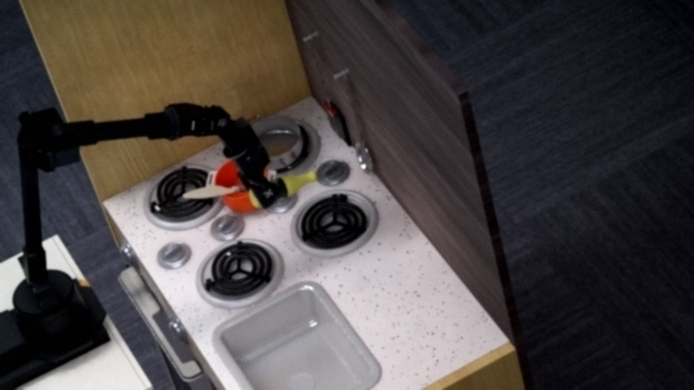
### Quick check: width of the knob near x=175, y=257 (m)? Reply in plain English.
The real-world width of the knob near x=175, y=257 is close to 0.06 m.

